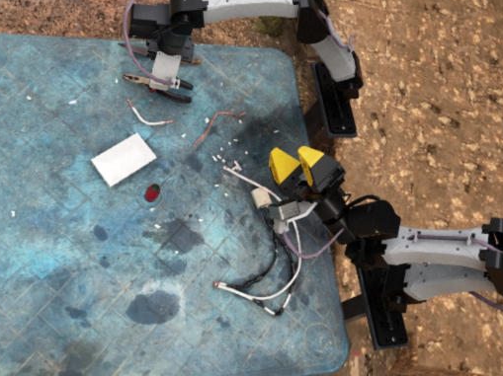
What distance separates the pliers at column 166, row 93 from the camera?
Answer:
From where the picture was taken, the pliers at column 166, row 93 are about 5 feet away.
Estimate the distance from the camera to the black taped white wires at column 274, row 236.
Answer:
The black taped white wires at column 274, row 236 lie at roughly 4 feet from the camera.
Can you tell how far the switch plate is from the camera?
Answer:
The switch plate lies at roughly 4 feet from the camera.
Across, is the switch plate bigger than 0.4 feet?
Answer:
No
